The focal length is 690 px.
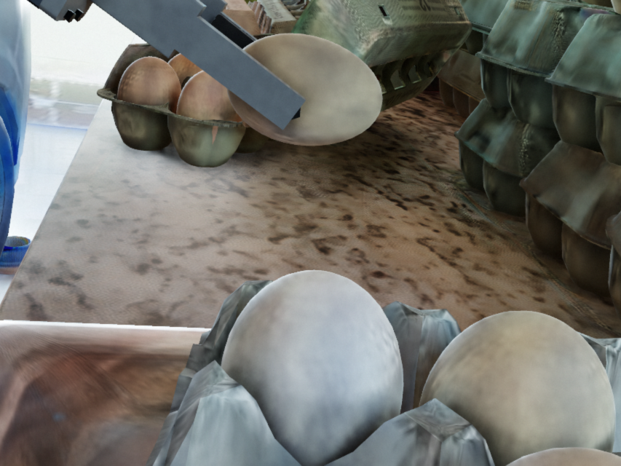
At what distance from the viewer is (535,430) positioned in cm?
14.0

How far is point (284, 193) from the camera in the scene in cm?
42.9

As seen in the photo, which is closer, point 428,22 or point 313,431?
point 313,431

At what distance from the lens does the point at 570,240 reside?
1.139 ft

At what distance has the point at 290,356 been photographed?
0.143m

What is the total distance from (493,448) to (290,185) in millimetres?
315

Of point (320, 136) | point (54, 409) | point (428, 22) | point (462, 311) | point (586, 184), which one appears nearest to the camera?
point (54, 409)

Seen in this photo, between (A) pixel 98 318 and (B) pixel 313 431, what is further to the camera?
(A) pixel 98 318

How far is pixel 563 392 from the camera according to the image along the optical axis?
14.2 cm

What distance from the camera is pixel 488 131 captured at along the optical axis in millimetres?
466

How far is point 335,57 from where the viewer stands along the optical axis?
252mm

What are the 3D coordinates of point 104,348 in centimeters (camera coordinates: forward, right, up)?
(22.1, -6.6, -3.7)

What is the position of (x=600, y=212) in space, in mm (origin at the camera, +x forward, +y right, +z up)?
(330, 139, 10)

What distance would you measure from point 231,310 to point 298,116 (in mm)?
97

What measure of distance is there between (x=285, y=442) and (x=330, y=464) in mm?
11

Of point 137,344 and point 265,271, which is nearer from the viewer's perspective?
point 137,344

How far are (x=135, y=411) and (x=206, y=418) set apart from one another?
0.087 meters

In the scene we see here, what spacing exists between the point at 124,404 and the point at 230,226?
0.165 m

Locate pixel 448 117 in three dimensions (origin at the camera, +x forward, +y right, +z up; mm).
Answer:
(736, 147, 123)

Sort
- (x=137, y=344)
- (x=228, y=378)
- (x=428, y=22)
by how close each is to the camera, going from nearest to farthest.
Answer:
(x=228, y=378), (x=137, y=344), (x=428, y=22)

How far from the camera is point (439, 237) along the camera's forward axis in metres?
0.397

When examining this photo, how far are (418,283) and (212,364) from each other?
0.667 ft

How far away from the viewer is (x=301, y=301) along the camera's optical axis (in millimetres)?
148
